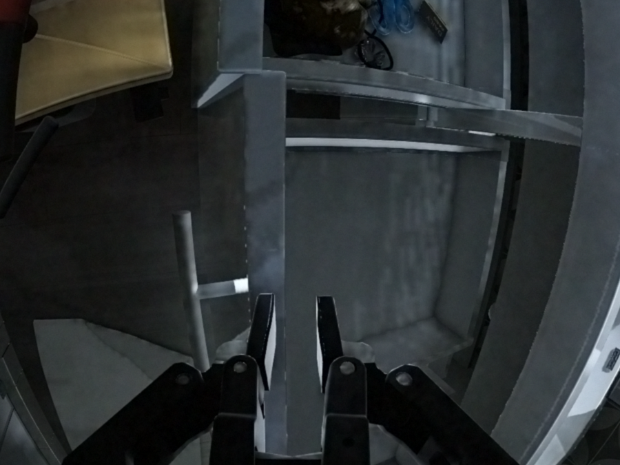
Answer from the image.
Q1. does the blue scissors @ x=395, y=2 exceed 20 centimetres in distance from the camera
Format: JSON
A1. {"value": true}

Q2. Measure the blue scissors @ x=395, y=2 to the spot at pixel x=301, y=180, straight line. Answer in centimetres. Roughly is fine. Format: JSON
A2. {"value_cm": 24}

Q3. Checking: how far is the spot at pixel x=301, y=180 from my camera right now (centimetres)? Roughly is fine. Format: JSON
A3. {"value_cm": 36}

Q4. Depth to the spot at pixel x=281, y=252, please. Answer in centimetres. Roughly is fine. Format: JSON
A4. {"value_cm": 16}

